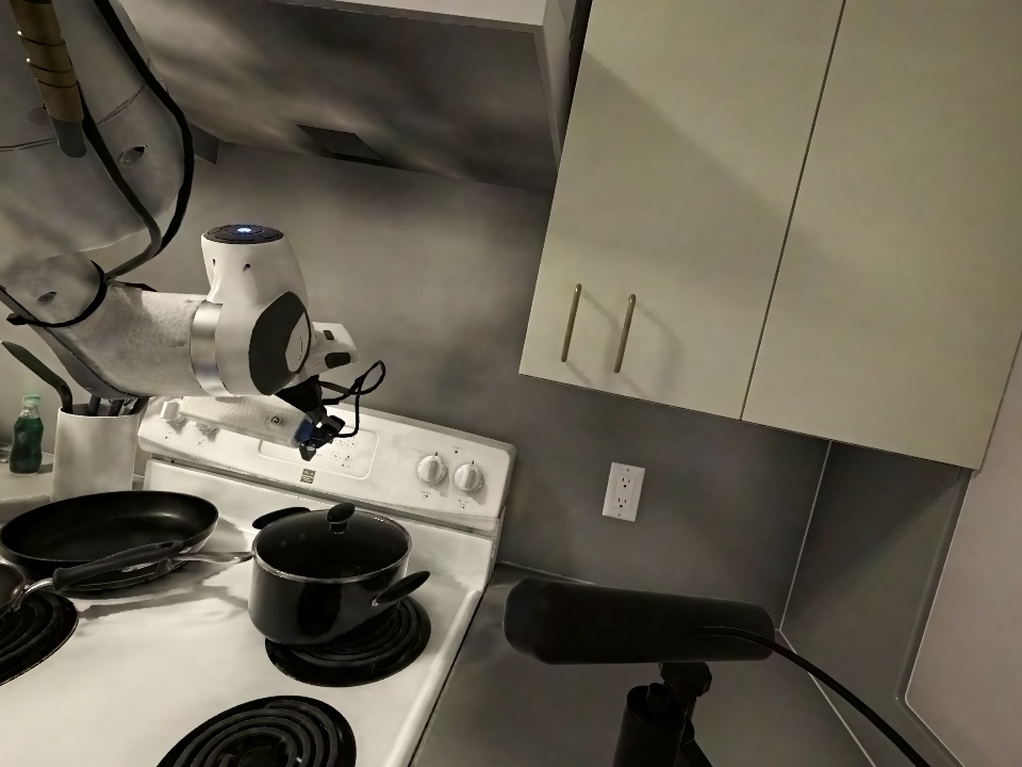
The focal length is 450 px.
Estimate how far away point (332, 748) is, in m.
0.49
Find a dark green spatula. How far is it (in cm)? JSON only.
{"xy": [23, 353], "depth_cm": 85.5}
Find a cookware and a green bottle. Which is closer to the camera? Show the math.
Cookware: at (374, 549), depth ≈ 67.9 cm
Green bottle: at (27, 460), depth ≈ 95.7 cm
Compare the depths: 67.9 < 95.7
Answer: cookware
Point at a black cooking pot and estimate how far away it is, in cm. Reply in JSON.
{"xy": [298, 609], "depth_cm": 60.0}
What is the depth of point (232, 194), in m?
0.98
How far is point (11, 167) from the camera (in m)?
0.19
